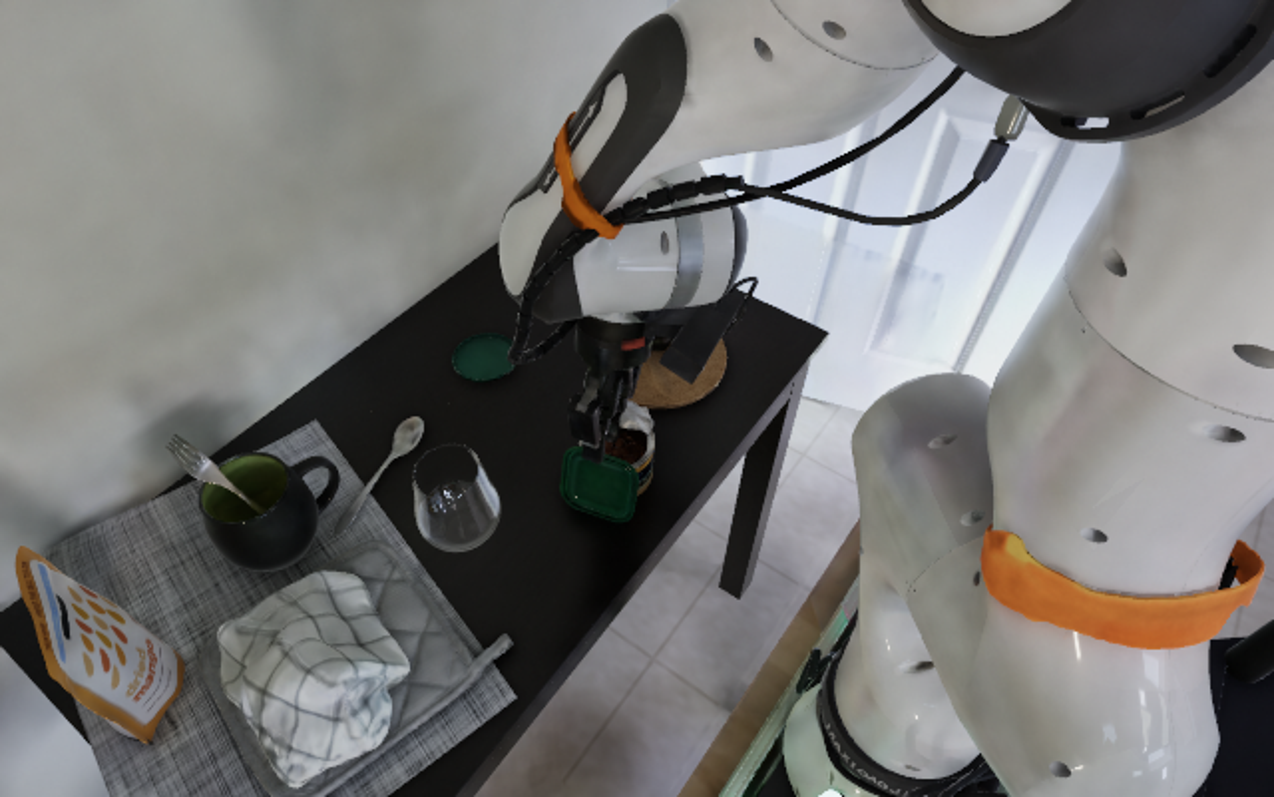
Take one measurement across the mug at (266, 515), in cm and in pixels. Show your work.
Physical size ≈ 11.9 cm
Endpoints: (263, 571), (271, 454)
Size in the image = √((271 - 263)² + (571 - 454)²) = 117 px
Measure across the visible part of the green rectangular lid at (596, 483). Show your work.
Physical size ≈ 8.9 cm
Endpoints: (561, 473), (636, 495)
Size in the image = √((636 - 561)² + (495 - 473)²) = 78 px
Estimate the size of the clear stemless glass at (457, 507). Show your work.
Physical size ≈ 11.2 cm
Endpoints: (453, 444), (460, 551)
Size in the image = √((460 - 453)² + (551 - 444)²) = 107 px
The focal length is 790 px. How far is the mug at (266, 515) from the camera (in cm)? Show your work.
Depth = focal length × physical size / size in the image = 790 × 11.9 / 117 = 80.4 cm
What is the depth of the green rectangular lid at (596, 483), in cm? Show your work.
Depth = focal length × physical size / size in the image = 790 × 8.9 / 78 = 90.1 cm
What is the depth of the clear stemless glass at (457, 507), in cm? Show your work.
Depth = focal length × physical size / size in the image = 790 × 11.2 / 107 = 82.7 cm
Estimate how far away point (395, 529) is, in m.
0.882
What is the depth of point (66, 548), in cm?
84.6
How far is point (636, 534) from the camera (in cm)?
88.3
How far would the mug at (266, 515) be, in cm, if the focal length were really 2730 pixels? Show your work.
Depth = focal length × physical size / size in the image = 2730 × 11.9 / 117 = 277.7 cm
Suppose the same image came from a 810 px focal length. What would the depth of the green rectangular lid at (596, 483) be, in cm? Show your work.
Depth = focal length × physical size / size in the image = 810 × 8.9 / 78 = 92.4 cm
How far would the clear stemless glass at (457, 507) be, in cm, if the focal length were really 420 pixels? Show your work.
Depth = focal length × physical size / size in the image = 420 × 11.2 / 107 = 44.0 cm
